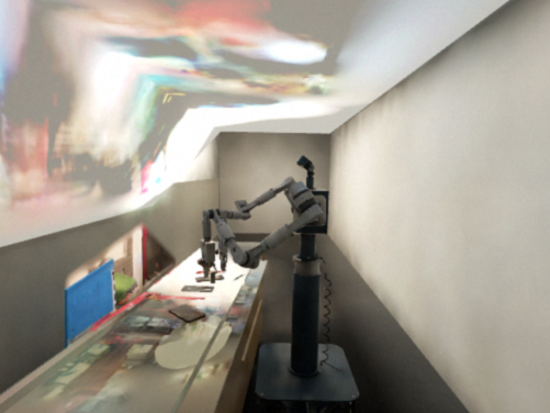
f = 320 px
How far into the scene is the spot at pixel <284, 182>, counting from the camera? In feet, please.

6.8 ft

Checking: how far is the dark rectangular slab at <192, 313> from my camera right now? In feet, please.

4.4 ft

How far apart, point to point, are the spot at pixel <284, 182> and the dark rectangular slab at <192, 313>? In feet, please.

3.4 ft

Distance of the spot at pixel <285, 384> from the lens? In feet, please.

5.5 ft

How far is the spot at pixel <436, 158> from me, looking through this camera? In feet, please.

7.6 ft

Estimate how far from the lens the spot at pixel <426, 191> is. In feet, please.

8.1 ft

